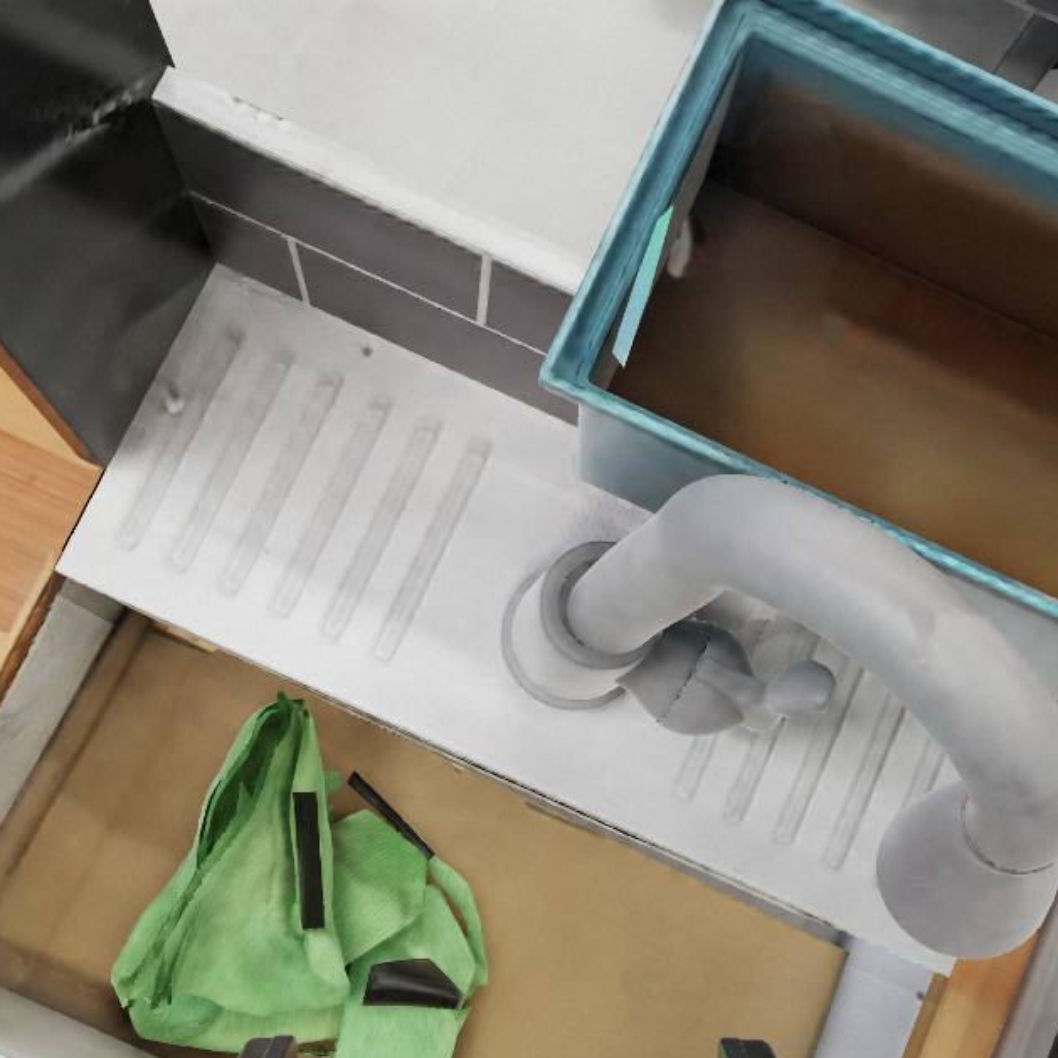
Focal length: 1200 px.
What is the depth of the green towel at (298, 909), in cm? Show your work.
Actual span: about 12.0 cm
Endpoints: (191, 851), (467, 1000)
Apparent span = sqrt((467 - 191)^2 + (1000 - 851)^2) = 314 px
Depth = focal length * actual span / apparent span = 1200 * 12.0 / 314 = 45.9 cm
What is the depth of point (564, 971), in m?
0.478
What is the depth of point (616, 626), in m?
0.293
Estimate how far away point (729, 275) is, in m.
0.311
